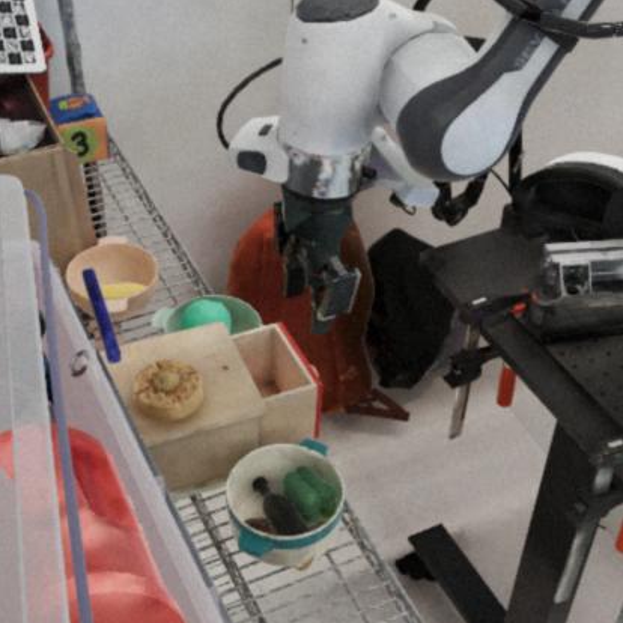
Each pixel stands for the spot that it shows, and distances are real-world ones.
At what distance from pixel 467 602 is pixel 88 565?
1.287 m

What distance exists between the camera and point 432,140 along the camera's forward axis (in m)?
0.872

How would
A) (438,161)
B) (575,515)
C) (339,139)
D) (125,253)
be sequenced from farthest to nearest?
(125,253)
(575,515)
(339,139)
(438,161)

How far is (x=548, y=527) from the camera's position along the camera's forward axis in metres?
1.462

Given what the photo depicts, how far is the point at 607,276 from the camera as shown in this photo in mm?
1361

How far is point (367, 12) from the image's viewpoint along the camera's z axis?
884mm

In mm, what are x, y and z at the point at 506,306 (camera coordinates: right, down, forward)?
(243, -6, 1314)

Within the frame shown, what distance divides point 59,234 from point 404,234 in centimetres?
95.3

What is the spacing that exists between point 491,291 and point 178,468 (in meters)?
0.491

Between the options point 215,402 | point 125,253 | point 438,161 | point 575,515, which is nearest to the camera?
point 438,161

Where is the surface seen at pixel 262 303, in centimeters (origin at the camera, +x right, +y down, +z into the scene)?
(-9.4, -1.6, 201.3)

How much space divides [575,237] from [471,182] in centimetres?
16.5

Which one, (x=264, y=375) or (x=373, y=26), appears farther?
(x=264, y=375)

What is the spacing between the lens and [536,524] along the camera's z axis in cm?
149.0

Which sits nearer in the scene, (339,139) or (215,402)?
(339,139)

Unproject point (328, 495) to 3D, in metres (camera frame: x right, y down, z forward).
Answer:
(0.018, 0.195, 1.103)

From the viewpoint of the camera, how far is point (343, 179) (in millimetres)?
973

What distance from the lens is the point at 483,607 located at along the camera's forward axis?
1791mm

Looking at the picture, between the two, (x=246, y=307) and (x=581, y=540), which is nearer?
(x=581, y=540)

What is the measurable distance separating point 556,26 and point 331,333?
4.344ft

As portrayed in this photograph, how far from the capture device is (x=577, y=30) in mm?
814

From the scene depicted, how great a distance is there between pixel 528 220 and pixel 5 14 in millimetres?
762

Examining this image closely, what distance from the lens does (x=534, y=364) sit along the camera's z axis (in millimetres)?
1267
